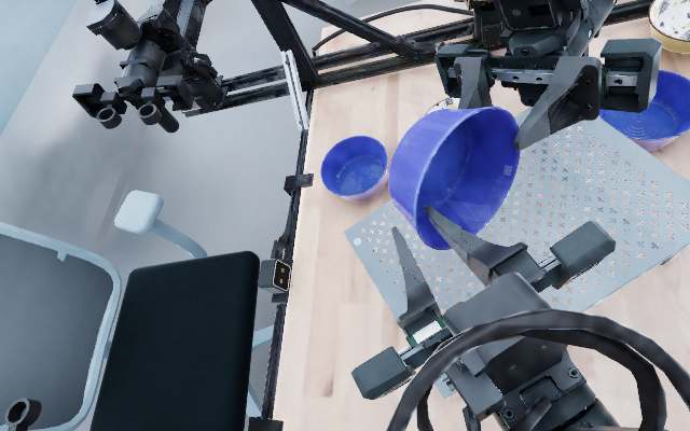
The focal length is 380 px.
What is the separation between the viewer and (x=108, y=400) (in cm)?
105.7

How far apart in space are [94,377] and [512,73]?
1.27m

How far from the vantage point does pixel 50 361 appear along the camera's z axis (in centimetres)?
97.6

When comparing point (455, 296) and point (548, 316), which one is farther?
point (455, 296)

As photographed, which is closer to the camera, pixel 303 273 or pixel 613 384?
pixel 613 384

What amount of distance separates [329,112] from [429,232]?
507 millimetres

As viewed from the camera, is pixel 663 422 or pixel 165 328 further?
pixel 165 328

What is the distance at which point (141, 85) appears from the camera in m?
0.65

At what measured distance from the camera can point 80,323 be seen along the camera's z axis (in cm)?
106.8

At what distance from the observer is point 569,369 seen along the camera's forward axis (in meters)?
0.20

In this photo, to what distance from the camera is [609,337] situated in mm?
105

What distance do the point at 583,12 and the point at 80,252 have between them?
1232 mm

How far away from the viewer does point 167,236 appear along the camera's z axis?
3.639 feet

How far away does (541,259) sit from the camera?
0.39 m

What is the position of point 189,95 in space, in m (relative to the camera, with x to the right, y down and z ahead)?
(-0.272, -0.210, 0.662)

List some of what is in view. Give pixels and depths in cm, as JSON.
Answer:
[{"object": "blue bowl", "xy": [361, 178], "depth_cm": 66.7}]

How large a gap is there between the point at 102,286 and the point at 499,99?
3.872 ft

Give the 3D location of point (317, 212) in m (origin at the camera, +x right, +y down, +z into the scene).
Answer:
(-0.049, -0.005, 0.671)
